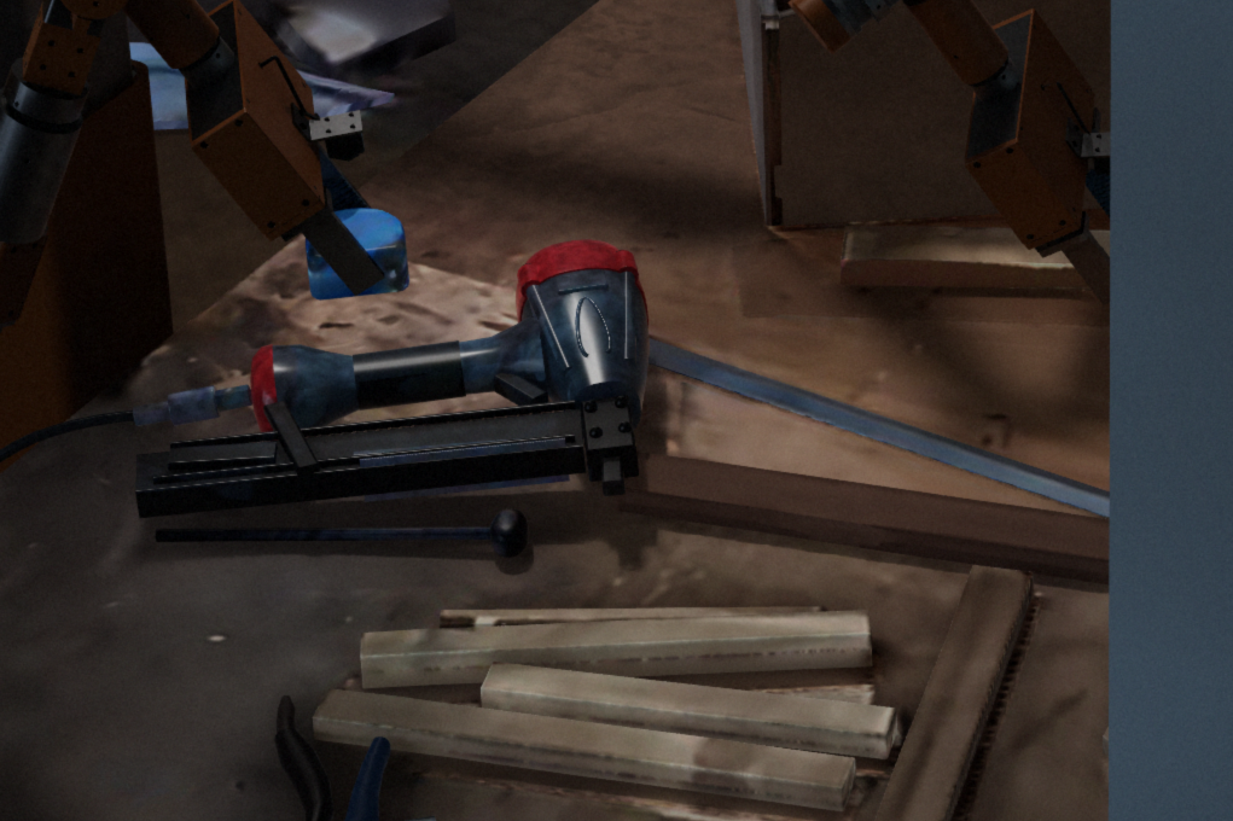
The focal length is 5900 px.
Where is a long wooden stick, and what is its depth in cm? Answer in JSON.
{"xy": [922, 770], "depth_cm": 373.7}
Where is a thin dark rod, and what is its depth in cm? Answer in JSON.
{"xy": [509, 523], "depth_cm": 397.9}
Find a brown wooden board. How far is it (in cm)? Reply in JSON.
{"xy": [901, 525], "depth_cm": 397.2}
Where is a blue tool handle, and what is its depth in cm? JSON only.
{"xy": [358, 811], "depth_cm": 371.7}
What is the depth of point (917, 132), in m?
4.318
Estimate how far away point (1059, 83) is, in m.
4.178
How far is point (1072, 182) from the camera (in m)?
4.166
